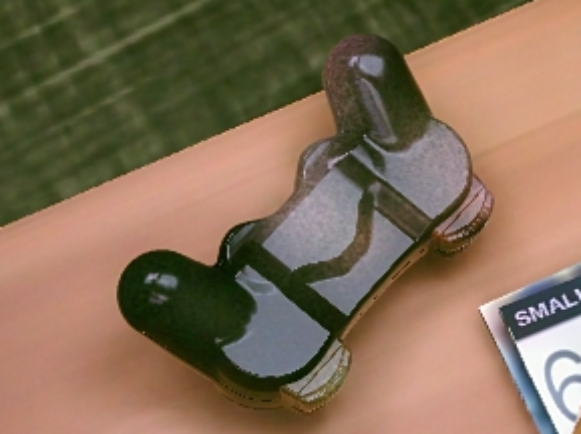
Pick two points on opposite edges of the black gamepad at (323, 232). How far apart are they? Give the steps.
Real size ≈ 13.9 cm
Edges: (195, 369), (434, 116)
Size in pixels = √((434 − 195)² + (369 − 116)²) = 348 px
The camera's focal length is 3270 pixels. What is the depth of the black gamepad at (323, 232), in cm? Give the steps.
Depth = focal length × real size / size in pixels = 3270 × 13.9 / 348 = 130.6 cm
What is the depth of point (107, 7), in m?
1.891
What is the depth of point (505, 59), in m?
1.340
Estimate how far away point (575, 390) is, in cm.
126.4
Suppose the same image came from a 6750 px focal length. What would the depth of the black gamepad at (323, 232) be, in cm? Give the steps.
Depth = focal length × real size / size in pixels = 6750 × 13.9 / 348 = 269.6 cm
